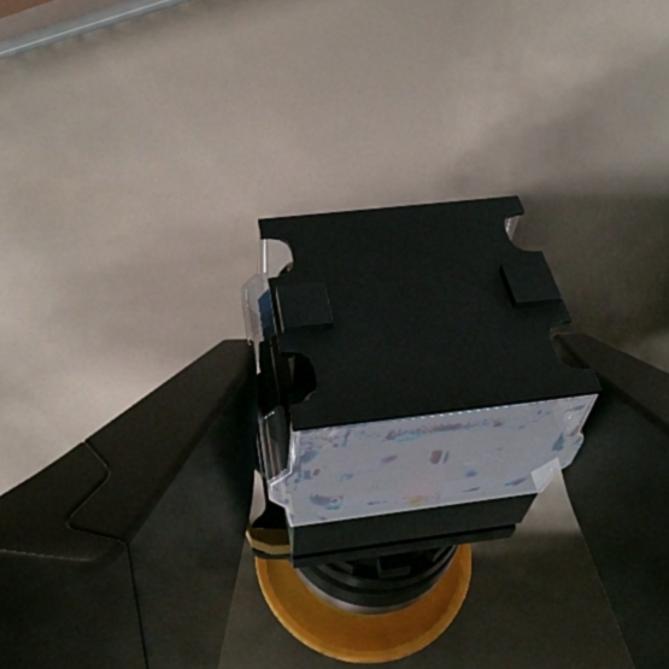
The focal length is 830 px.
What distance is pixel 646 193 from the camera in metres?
0.120

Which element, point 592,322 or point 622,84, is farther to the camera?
point 592,322

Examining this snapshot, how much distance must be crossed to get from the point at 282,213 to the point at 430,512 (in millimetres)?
57

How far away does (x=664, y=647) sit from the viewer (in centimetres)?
8.1

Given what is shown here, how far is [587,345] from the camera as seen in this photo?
0.102 meters

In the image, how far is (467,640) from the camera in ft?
0.798

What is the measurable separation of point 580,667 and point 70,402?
0.160 metres

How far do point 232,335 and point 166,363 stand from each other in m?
0.020

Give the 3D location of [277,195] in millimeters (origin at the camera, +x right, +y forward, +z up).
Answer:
(-9, 135, 23)

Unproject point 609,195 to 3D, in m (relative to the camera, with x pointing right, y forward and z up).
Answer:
(0.040, 0.122, 0.020)

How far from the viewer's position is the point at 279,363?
9.8cm

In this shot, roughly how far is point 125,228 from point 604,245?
0.082 meters

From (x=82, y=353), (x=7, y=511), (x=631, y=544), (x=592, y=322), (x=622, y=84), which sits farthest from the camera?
(x=82, y=353)

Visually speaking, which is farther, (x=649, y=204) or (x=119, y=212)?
(x=119, y=212)

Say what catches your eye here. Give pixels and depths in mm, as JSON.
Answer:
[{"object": "yellow button", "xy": [365, 459], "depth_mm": 90}]

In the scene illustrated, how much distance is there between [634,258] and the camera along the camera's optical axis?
12.9cm

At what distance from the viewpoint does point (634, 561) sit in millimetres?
86

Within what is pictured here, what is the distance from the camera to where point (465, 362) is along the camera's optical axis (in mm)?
88
